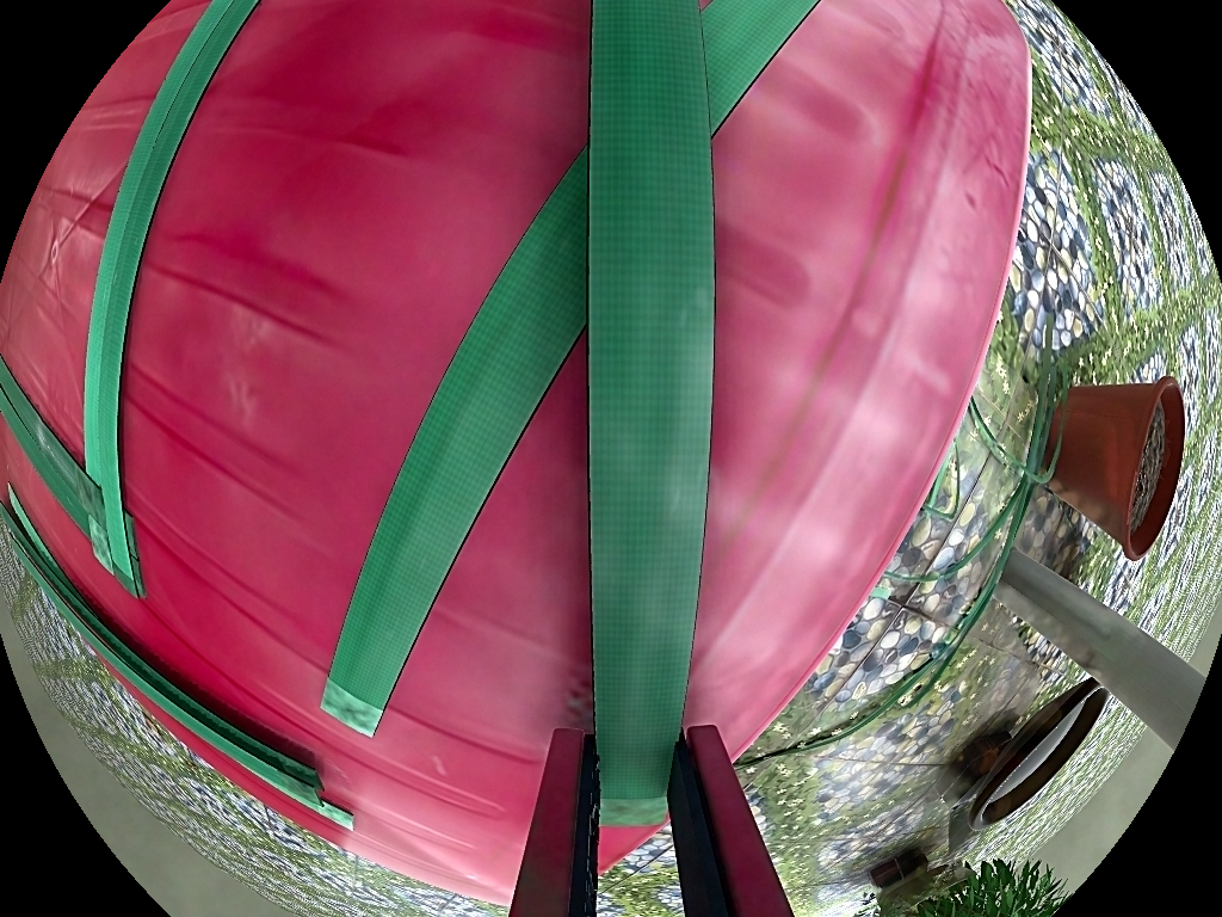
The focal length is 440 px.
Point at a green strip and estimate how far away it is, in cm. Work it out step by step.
Position in the image: (646, 511)
Edges: (587, 413), (712, 413)
Apparent size = 712 - 587 = 125 px
Actual size ~ 1.6 cm
Distance from the camera = focal length * actual size / apparent size = 440 * 1.6 / 125 = 5.6 cm
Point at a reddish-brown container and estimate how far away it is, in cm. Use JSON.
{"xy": [1090, 453], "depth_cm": 41.7}
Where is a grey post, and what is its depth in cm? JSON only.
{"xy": [1040, 608], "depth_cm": 46.2}
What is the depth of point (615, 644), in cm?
6.2
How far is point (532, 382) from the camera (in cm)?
6.4
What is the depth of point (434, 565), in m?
0.071
